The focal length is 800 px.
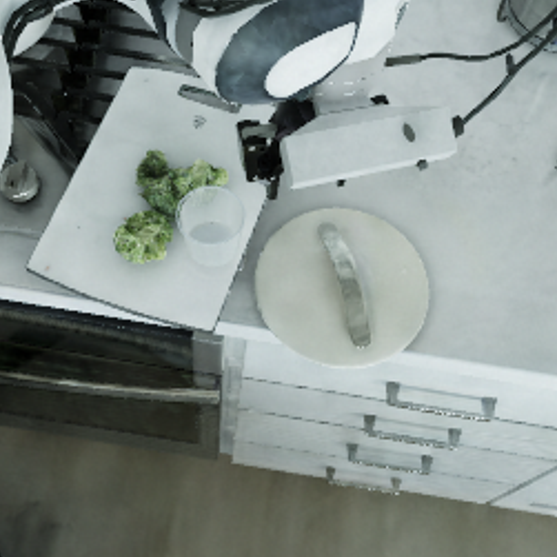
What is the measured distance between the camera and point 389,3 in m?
0.539

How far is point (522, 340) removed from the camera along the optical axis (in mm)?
919

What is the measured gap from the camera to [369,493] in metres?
1.763

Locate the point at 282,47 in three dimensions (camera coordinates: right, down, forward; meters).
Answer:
(0.003, -0.138, 0.478)

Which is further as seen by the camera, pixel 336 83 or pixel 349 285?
pixel 349 285

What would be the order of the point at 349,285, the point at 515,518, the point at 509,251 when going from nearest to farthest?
the point at 349,285 < the point at 509,251 < the point at 515,518

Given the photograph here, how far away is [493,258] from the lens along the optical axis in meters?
0.961

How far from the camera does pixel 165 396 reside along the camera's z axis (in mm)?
1096

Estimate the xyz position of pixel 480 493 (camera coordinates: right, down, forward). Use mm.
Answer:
(398, 425, 1573)

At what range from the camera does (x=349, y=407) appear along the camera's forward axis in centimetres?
117.4

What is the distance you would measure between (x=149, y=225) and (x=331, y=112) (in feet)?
0.980

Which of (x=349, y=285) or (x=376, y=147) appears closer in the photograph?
(x=376, y=147)

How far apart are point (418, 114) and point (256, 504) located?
128.9 centimetres

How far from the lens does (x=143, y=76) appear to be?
96.0cm

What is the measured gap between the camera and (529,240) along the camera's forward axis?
3.199 ft

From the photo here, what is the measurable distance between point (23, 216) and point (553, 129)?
0.679 meters

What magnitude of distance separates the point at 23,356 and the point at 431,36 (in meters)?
0.730
